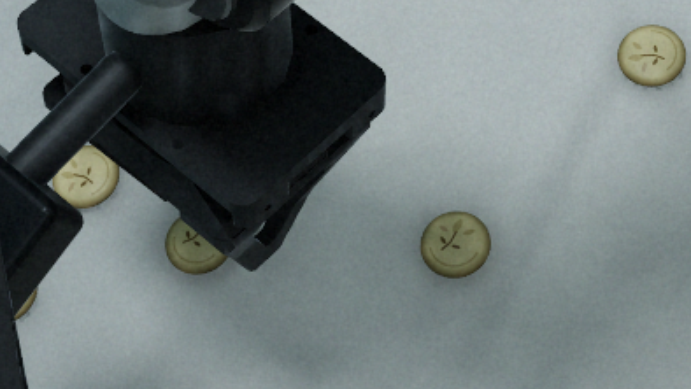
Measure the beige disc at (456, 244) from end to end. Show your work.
True size ~ 2.5 cm
Edges: (421, 244), (491, 244)
Apparent size = 491 - 421 = 70 px
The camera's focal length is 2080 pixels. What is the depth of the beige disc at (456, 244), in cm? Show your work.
Distance from the camera = focal length * true size / apparent size = 2080 * 2.5 / 70 = 74.3 cm
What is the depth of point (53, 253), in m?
0.591
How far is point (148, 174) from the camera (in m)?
0.637
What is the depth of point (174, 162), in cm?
61.5
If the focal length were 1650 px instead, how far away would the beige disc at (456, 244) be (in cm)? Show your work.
Distance from the camera = focal length * true size / apparent size = 1650 * 2.5 / 70 = 58.9 cm
